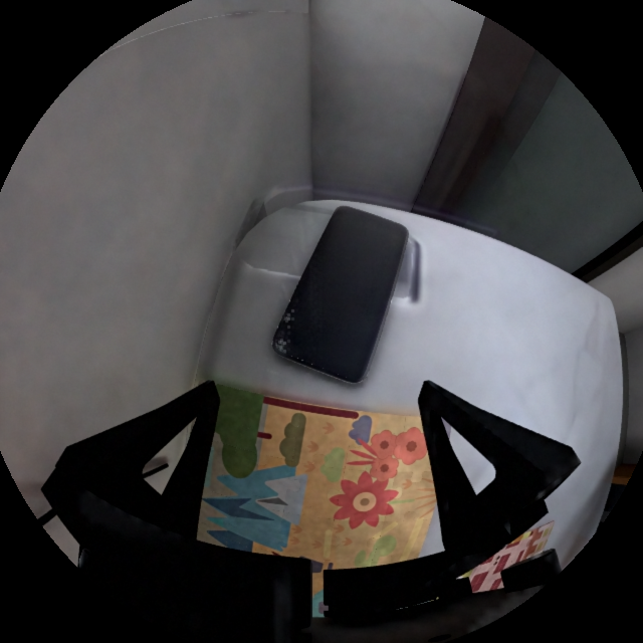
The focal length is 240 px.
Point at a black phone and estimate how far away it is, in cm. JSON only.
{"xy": [325, 334], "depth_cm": 19.6}
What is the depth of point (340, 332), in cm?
19.7
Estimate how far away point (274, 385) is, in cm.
19.4
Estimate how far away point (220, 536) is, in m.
0.145
